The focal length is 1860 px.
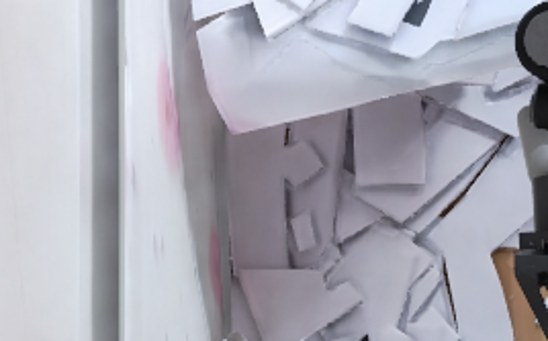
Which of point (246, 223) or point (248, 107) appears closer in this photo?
point (248, 107)

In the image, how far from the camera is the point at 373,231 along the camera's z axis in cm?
180.8

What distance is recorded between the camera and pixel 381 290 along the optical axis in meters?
1.783

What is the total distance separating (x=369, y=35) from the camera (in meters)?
1.624

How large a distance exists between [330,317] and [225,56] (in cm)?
28.6

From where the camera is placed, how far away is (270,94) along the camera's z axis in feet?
5.395

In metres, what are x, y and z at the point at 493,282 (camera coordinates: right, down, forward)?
(0.210, 0.107, 1.769)

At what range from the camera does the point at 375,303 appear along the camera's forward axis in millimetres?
1779

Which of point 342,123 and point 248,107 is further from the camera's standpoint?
point 342,123

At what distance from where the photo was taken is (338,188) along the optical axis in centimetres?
181.4

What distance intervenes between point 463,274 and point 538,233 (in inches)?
14.84

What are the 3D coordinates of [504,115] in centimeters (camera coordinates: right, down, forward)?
(22.5, -5.4, 181.1)

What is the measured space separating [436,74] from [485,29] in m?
0.058

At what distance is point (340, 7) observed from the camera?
1638 mm

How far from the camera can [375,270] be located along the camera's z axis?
1.792 metres

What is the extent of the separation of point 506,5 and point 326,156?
0.289 metres

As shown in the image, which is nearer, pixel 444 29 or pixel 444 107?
pixel 444 29

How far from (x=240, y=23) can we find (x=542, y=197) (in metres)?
0.358

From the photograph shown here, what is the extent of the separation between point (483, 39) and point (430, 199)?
23.3cm

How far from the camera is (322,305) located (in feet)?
5.827

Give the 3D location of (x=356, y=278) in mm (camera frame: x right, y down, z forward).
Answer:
(80, 104, 1792)
